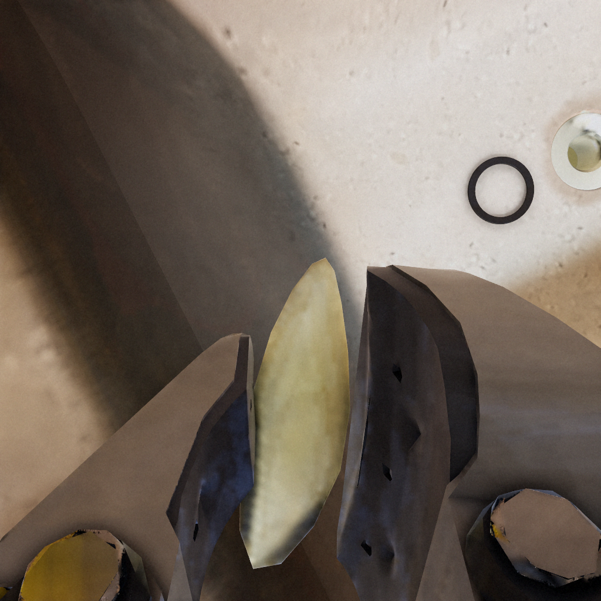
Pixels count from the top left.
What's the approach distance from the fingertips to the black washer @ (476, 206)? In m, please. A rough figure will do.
Approximately 0.27 metres.
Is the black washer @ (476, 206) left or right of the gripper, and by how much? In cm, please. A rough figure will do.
Something like 13 centimetres right.
